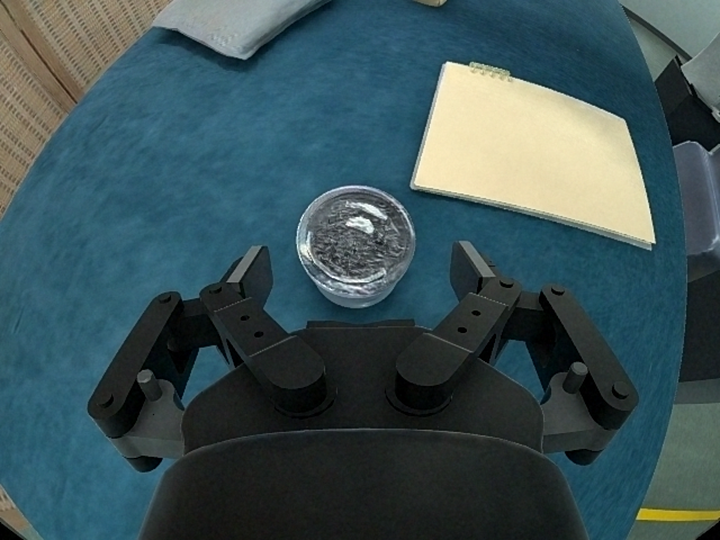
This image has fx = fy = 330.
Query: the move, not forward, that aims the claw at the yellow notebook @ (501, 159) (cm)?
Result: 10.4 centimetres right / 3.9 centimetres up
Query: Tell me how the hand must move, in its own frame, to be at the point at (326, 199). In cm, please.
Result: 1.7 centimetres left / 2.3 centimetres up / 1.9 centimetres forward
Query: gripper to the point at (10, 289) move?? left right up down fwd back
In cm, please.
Result: 34.0 centimetres left / 3.7 centimetres down / 1.6 centimetres forward
Query: Is the point at (639, 162) less than 20 centimetres from where the fingers end? Write 1 for yes and 0 for no.
Result: 0
Query: Along the gripper's pointing direction, how far is the fingertip plane from the yellow notebook @ (501, 159) (cm)?
Result: 8.9 centimetres
